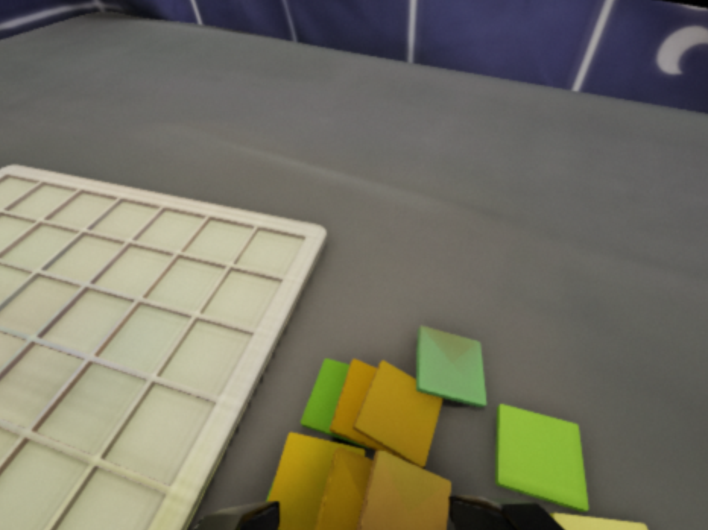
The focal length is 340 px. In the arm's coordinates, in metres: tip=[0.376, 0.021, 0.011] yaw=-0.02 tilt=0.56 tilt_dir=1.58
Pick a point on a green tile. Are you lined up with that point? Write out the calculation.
Green tile: pixel (456, 368)
Going straight down, the gripper lands at: (365, 517)
Offset right in the picture ≈ 0.037 m
Offset up in the picture ≈ 0.047 m
Picture right, in the arm's axes = (cos(yaw), sin(yaw)) = (cos(-0.02), sin(-0.02)) = (1.000, -0.020)
Picture up, in the arm's axes = (-sin(yaw), cos(yaw)) = (0.020, 1.000)
Move = offset right × picture right + offset up × picture up = 0.037 × (1.000, -0.020) + 0.047 × (0.020, 1.000) = (0.038, 0.046) m
Goal = tip + move = (0.376, 0.021) + (0.038, 0.046) = (0.414, 0.067) m
Distance to move = √(0.038² + 0.046²) = 0.060 m
Lined up (within 0.02 m)? 0.060 ≥ 0.02, so no
